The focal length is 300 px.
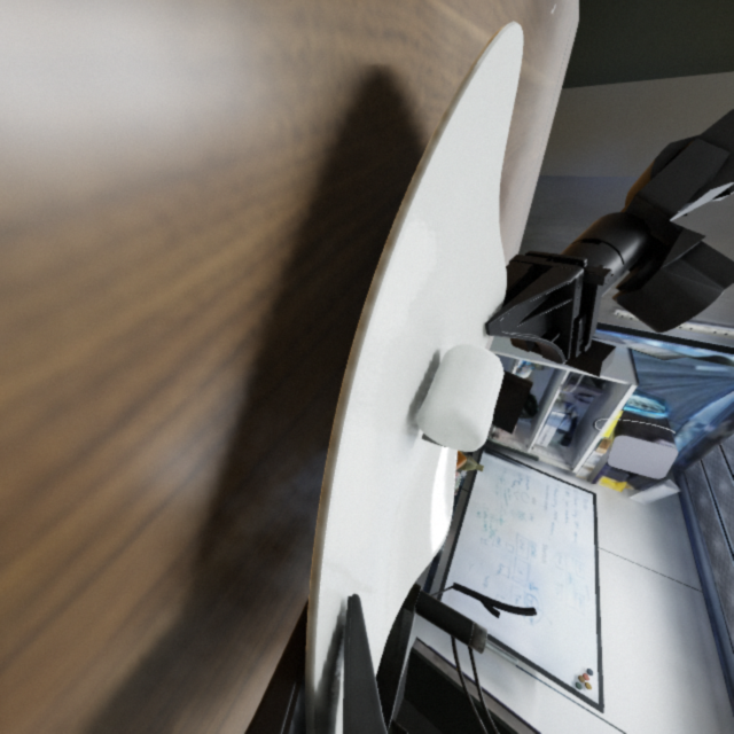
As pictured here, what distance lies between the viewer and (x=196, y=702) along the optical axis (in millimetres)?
82

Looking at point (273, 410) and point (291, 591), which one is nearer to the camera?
point (273, 410)

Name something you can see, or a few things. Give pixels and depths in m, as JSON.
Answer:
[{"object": "white bandage roll", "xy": [468, 418], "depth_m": 0.127}]

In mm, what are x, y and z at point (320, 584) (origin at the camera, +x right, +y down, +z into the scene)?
(-9, 40, 55)

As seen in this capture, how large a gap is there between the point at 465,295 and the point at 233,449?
16.0 cm

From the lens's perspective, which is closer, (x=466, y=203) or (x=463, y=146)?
(x=463, y=146)

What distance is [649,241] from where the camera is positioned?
284 mm

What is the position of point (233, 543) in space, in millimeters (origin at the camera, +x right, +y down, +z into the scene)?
(-35, 46, 78)

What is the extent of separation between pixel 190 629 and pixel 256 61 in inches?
4.73

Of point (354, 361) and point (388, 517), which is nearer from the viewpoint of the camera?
point (354, 361)

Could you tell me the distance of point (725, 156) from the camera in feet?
0.773

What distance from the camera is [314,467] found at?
0.350ft

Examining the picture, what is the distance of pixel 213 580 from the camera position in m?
0.075

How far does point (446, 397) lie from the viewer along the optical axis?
0.439 ft

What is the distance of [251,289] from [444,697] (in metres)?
0.836

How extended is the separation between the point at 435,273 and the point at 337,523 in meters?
0.099

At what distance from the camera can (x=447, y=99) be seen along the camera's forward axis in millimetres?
125

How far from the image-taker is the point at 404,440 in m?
0.141
